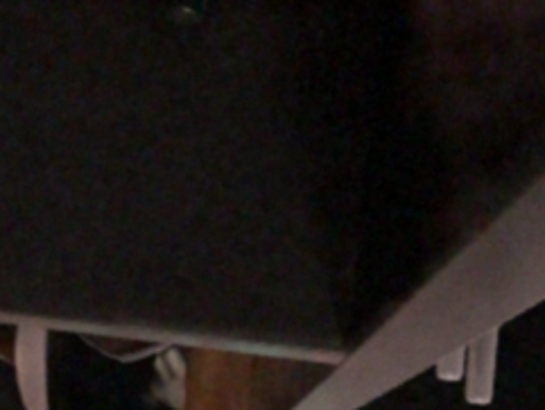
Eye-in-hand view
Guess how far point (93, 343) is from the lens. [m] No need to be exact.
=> 0.70 m from the camera.
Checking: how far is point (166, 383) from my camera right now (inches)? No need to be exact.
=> It's 28 in away.
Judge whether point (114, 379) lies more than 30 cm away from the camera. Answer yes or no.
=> Yes
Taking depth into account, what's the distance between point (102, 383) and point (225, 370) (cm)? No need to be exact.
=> About 7 cm apart.
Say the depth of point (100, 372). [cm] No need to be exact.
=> Estimated at 70 cm.
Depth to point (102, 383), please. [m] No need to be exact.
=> Depth: 0.70 m.
